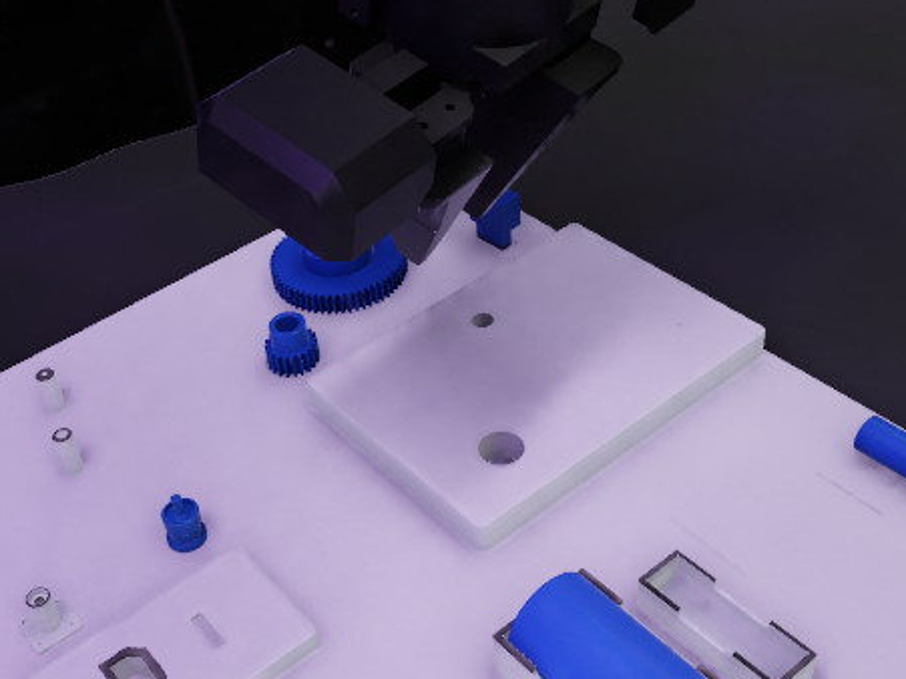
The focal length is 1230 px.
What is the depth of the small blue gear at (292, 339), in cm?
49.6
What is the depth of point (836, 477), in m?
0.43
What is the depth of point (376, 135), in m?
0.33
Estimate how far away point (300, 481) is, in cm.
46.5
